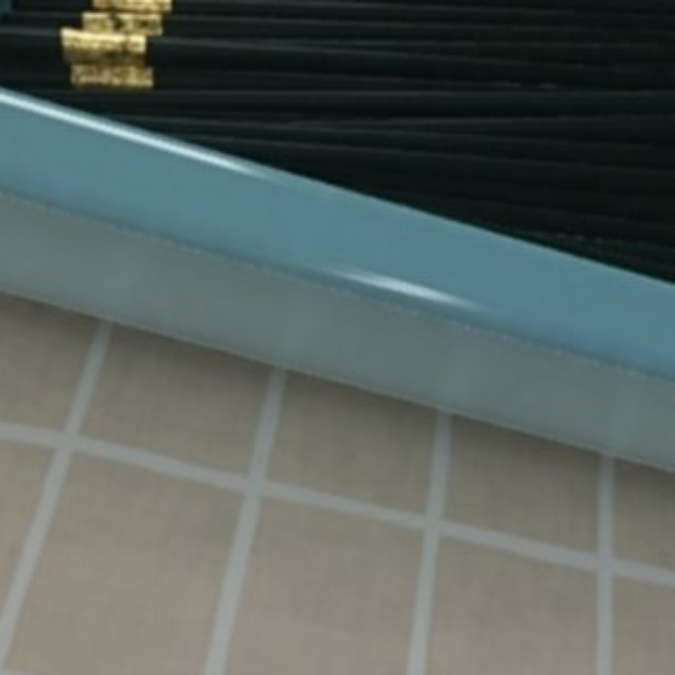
Let me know the depth of point (188, 308). Use metres.
0.208 m
Let me know the depth of point (467, 205). Use metres.
0.258 m
Let me know the depth of point (318, 486). Use metres.
0.224 m
